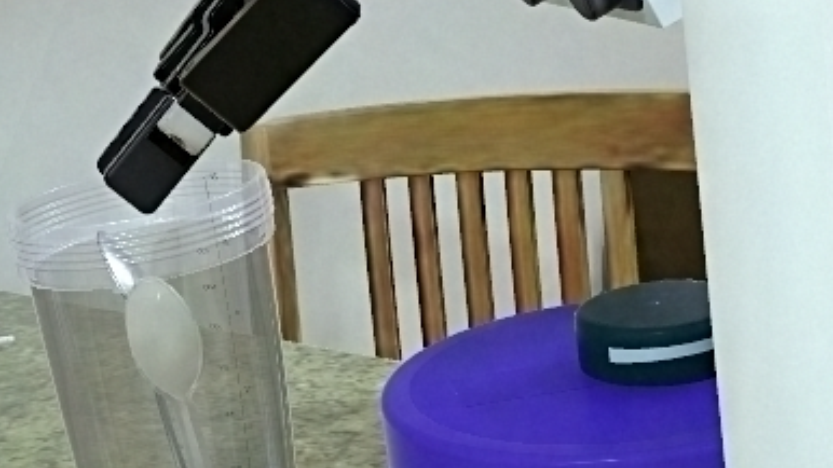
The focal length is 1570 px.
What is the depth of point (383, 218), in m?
1.420
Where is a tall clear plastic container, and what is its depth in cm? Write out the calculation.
Pixel: (190, 337)
Endpoints: (67, 439), (288, 405)
Size in pixels = √((288 - 67)² + (439 - 405)²) = 224 px
True size ≈ 8.6 cm
Depth = focal length × true size / size in pixels = 1570 × 8.6 / 224 = 60.3 cm
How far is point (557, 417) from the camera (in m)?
0.354
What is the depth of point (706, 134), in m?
0.236
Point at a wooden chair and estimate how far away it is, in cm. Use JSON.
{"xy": [426, 136], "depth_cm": 138.9}
